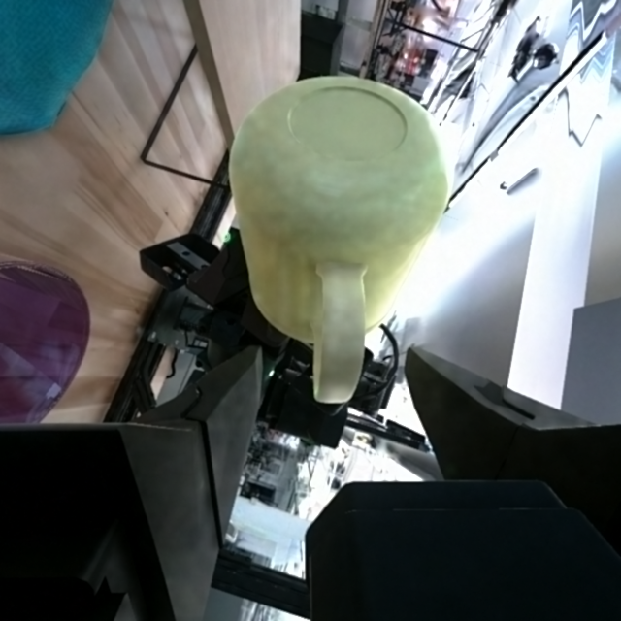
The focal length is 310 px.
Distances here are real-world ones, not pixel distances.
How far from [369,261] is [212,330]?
136 mm

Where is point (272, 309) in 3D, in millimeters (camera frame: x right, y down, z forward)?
(-18, -1, 149)

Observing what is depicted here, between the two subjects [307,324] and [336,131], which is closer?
[336,131]

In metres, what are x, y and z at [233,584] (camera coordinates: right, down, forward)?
(-0.117, 0.417, 0.470)

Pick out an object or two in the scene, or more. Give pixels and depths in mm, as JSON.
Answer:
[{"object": "yellow mug", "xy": [363, 208], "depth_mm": 88}]

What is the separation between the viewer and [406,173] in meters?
0.091

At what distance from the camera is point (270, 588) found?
47.1 cm

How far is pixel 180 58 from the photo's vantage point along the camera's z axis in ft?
1.330

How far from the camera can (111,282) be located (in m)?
0.415

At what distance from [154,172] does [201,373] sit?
30.2 cm

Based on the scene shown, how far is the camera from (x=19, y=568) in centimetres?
3.5

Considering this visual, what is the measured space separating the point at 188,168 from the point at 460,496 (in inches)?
23.08

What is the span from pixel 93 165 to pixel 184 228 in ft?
0.774

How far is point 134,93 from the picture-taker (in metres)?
0.349

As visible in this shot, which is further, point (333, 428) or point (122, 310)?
point (122, 310)

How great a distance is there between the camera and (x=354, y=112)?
10.3cm

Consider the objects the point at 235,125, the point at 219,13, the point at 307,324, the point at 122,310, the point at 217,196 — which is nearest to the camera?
the point at 307,324

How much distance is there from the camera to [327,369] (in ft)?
0.311
